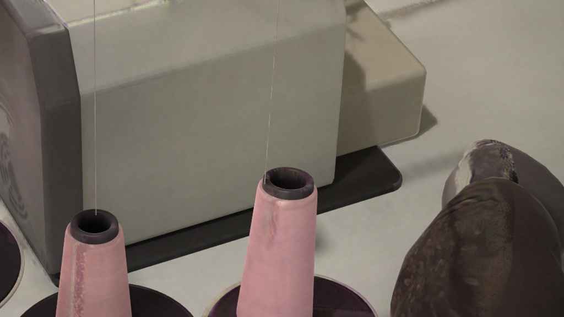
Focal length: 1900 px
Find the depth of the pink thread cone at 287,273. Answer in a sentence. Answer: Its depth is about 1.19 m.
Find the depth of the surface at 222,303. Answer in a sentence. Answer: Its depth is about 1.26 m.
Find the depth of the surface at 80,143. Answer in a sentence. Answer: Its depth is about 1.36 m.
